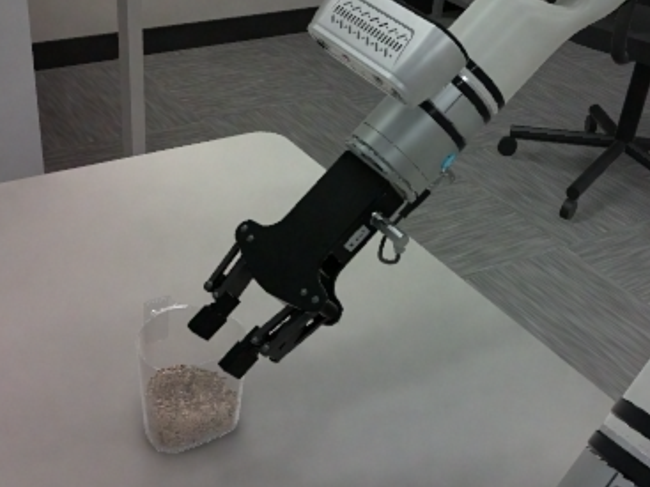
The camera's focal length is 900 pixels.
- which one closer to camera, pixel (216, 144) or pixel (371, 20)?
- Pixel (371, 20).
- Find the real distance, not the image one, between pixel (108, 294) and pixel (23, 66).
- About 29.5 cm.
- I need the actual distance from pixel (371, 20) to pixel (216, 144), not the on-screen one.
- About 50.7 cm.
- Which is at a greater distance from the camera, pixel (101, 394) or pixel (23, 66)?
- Pixel (23, 66).
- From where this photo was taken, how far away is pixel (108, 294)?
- About 72.4 cm.
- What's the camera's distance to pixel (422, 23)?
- About 45.2 cm.
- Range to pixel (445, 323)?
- About 73.0 cm.
